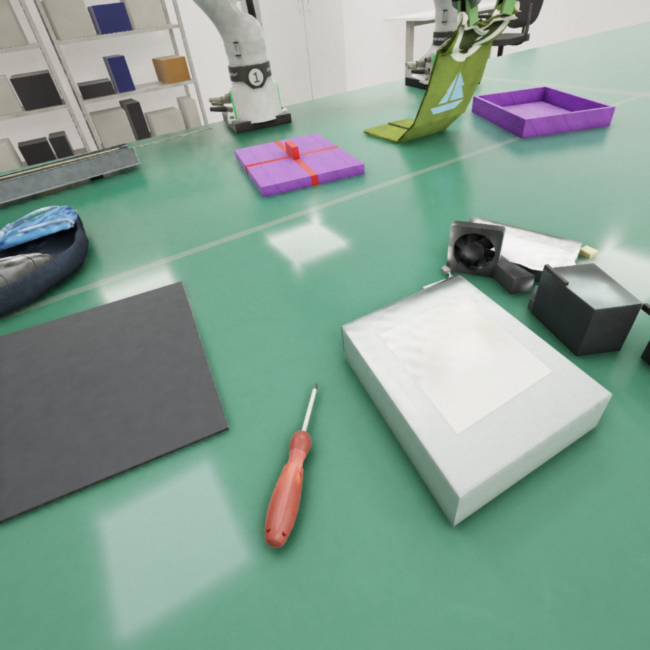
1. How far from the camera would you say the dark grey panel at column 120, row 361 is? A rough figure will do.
45 centimeters.
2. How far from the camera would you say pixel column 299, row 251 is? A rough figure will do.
61 centimeters.
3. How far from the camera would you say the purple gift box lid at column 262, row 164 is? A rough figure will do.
88 centimeters.
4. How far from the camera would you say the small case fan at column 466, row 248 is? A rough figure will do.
50 centimeters.
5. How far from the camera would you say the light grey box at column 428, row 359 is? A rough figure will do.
35 centimeters.
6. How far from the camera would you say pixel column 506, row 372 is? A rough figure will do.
33 centimeters.
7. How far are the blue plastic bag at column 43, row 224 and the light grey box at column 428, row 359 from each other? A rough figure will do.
66 centimeters.
